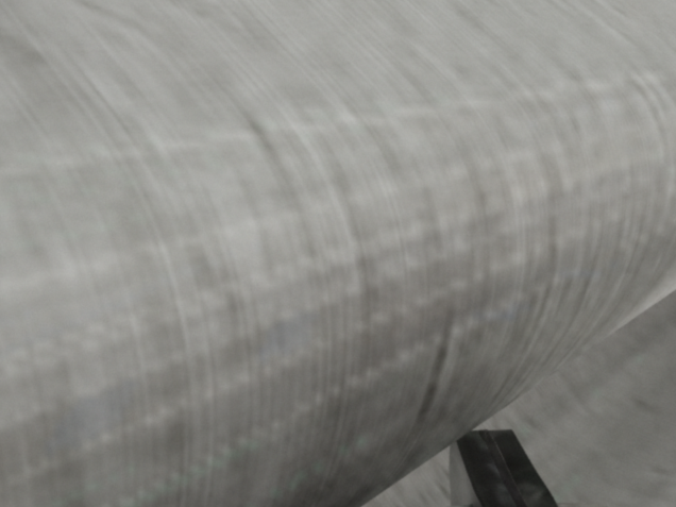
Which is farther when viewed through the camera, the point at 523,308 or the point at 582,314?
the point at 582,314

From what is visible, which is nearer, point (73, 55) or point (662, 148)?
point (73, 55)

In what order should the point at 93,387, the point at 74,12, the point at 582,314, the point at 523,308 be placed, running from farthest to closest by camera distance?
the point at 582,314 > the point at 523,308 > the point at 74,12 > the point at 93,387

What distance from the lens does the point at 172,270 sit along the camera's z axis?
79 millimetres

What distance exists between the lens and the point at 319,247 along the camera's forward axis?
0.09m

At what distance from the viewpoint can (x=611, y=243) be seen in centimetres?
14.6

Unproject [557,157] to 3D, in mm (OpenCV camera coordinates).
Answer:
(34, -15, 131)

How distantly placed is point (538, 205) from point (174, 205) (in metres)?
0.06

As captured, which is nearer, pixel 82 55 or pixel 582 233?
pixel 82 55

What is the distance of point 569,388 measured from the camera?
0.44 meters

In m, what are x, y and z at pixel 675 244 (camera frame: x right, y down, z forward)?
(0.069, -0.002, 0.174)

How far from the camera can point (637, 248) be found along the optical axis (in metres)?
0.16

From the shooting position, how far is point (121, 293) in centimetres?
7.5

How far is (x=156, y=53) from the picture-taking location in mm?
95

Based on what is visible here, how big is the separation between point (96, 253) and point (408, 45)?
6.8 centimetres

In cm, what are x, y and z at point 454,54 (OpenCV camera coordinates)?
(1.8, -3.1, 13.1)

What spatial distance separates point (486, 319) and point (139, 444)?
5.8 cm

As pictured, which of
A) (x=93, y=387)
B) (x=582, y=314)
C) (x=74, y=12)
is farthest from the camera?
(x=582, y=314)

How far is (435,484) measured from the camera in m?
0.36

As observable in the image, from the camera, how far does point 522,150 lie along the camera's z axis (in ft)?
0.41

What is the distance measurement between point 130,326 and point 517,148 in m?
0.07

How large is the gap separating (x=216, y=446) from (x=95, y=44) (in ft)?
0.15

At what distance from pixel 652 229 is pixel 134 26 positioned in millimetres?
105
